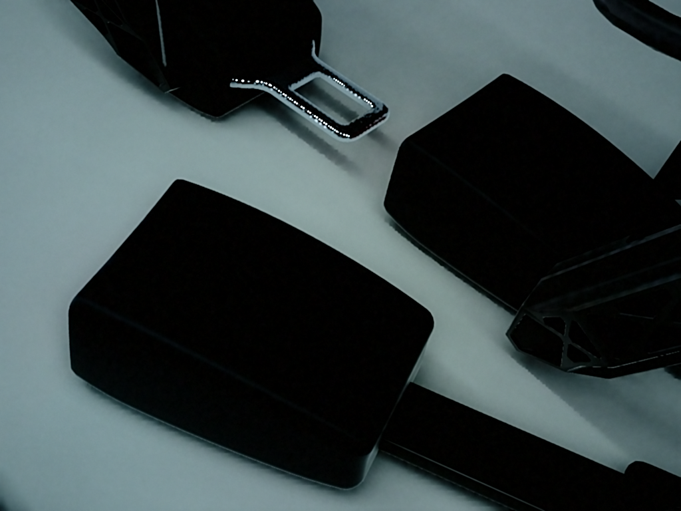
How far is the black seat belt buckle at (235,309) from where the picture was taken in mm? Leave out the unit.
223
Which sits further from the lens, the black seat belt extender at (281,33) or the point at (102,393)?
black seat belt extender at (281,33)
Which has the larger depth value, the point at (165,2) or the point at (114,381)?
point at (165,2)
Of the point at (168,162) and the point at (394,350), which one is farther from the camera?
point at (168,162)
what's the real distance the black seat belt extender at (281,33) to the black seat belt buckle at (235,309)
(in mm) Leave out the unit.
117
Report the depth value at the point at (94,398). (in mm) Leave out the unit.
242
